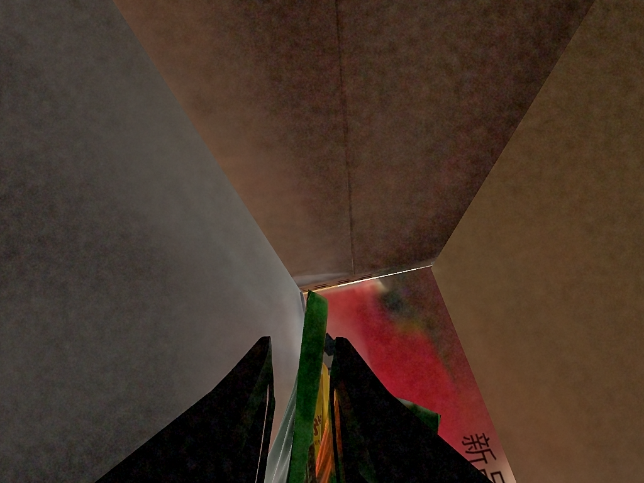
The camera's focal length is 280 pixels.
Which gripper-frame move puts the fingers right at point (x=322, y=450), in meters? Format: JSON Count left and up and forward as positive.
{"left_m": -0.009, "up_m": -0.108, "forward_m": 0.032}
